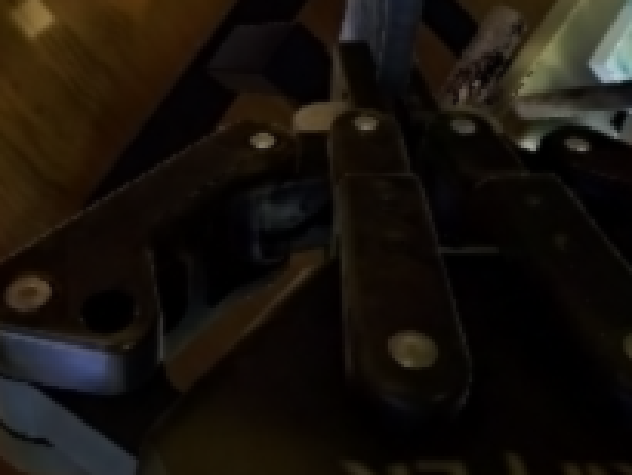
**Compare the depth of point (115,69) and point (534,214). Which is farther? Answer in a sentence.**
Of point (115,69) and point (534,214), the one sitting further away is point (115,69).

**What distance is there between point (44,131) and point (94,63) in centimetres? Answer in a sentence.**
The 3D distance between point (44,131) and point (94,63) comes to 12.1 cm.

**How far off is point (10,235) from point (242,226) in centimetres? Answer in a sentence.**
distance from point (242,226) to point (10,235) is roughly 101.9 cm

**Distance of point (44,131) from the lens in centimetres? Answer in a sentence.**
The z-distance from the camera to point (44,131) is 104.0 cm.

**is point (146,180) more distant from the lens than point (10,235)**
No

**how far is point (146,180) from point (115,69) in real life
Measure in centimetres. Answer in a sentence.**
Point (146,180) lies at a distance from point (115,69) of about 102.5 cm.

**Is point (94,63) set back farther from the camera than point (242,226)?**
Yes

